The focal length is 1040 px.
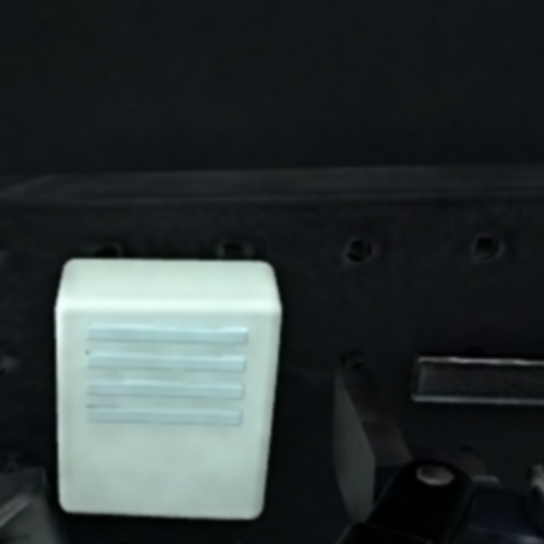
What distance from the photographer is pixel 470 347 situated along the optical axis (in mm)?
225

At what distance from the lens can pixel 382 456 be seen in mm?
167

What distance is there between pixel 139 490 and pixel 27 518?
37 millimetres

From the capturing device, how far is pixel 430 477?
0.514 feet

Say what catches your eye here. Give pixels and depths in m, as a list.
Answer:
- flat bar (523,370): 0.221 m

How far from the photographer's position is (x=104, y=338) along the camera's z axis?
0.190 meters

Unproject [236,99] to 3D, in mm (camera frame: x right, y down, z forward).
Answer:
(-7, -35, 207)

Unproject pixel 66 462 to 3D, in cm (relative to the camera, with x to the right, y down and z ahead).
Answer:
(-4.1, 3.7, 20.3)

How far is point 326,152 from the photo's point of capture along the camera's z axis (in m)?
0.214

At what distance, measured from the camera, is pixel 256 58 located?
0.203m

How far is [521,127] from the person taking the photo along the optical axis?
215mm

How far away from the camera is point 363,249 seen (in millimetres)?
217
